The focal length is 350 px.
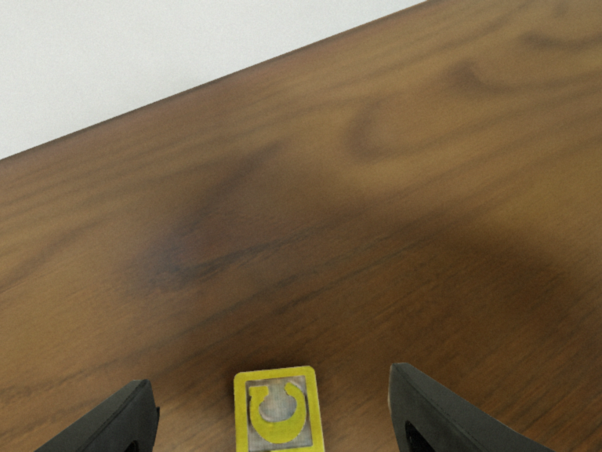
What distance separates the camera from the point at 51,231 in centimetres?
17.5

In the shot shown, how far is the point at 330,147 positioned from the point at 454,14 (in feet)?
0.530

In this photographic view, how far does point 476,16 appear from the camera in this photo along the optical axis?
27.3cm

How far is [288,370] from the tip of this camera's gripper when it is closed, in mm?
38

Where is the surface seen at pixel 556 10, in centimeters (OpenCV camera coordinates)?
(19.5, -16.5, 28.1)

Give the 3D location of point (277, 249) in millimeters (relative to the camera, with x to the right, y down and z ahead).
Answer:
(-13, 12, 180)

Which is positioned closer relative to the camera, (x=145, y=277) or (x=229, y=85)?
(x=145, y=277)

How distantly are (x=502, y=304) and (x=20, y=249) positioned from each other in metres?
0.242

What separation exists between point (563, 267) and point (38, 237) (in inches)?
10.69

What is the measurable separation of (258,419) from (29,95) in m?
0.262

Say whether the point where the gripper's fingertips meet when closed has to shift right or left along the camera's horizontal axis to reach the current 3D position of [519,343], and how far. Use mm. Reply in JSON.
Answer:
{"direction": "right", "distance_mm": 109}

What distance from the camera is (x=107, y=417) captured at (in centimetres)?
6.6

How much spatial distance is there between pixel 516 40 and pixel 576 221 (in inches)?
5.75

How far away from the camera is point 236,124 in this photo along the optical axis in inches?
8.39

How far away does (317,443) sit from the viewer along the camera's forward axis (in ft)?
0.392

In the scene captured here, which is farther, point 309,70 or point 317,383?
point 309,70

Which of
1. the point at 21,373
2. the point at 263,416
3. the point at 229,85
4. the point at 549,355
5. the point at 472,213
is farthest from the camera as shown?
the point at 229,85

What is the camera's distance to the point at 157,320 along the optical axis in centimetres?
16.0

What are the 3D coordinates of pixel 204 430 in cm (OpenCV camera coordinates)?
(-4.1, 8.5, 14.4)

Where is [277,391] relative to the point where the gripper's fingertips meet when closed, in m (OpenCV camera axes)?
(-0.001, 0.017, 0.034)

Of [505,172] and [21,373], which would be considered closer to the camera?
[21,373]

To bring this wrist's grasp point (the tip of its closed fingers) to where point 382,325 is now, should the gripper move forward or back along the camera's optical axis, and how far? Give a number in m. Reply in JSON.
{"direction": "forward", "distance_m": 0.076}

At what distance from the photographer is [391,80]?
0.238m

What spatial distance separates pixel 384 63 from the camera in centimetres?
24.4

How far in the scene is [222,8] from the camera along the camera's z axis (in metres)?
0.259

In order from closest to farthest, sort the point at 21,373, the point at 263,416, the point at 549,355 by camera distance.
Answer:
the point at 263,416
the point at 21,373
the point at 549,355

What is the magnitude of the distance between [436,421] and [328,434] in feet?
0.314
